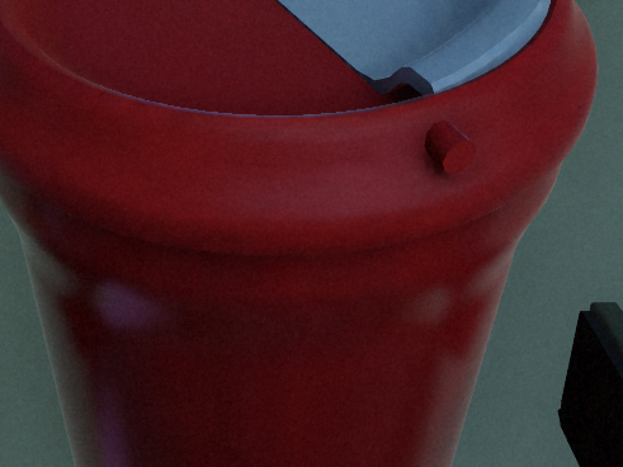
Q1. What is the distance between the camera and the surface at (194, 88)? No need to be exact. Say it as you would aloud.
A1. Fourteen centimetres.

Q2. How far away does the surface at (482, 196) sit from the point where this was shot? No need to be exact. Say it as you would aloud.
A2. Thirteen centimetres.

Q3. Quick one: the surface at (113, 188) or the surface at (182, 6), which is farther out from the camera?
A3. The surface at (182, 6).

